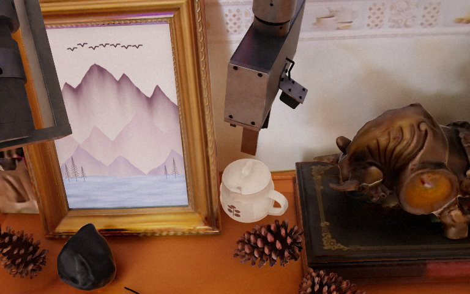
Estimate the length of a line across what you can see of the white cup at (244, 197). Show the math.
Physical span: about 10.3 cm
Edge pixels: (220, 199), (284, 196)
Span in the image = sqrt((284 - 220)^2 + (199 - 196)^2) = 64 px
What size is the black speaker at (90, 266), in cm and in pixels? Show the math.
Physical span: about 8.6 cm
Edge pixels: (66, 241), (107, 284)
Span in the image = sqrt((107 - 66)^2 + (284 - 241)^2) = 59 px
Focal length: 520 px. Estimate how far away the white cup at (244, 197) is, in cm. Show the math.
Distance from the camera = focal length * physical span / span in the image = 520 * 10.3 / 64 = 83.7 cm
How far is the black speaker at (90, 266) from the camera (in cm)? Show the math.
Distance from the camera = focal length * physical span / span in the image = 520 * 8.6 / 59 = 75.8 cm
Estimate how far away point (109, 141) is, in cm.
77.9
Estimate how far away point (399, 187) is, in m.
0.686
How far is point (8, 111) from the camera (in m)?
0.299
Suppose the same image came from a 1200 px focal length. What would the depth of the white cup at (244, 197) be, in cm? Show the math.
Distance from the camera = focal length * physical span / span in the image = 1200 * 10.3 / 64 = 193.1 cm
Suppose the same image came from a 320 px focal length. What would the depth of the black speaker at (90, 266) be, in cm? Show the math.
Distance from the camera = focal length * physical span / span in the image = 320 * 8.6 / 59 = 46.6 cm
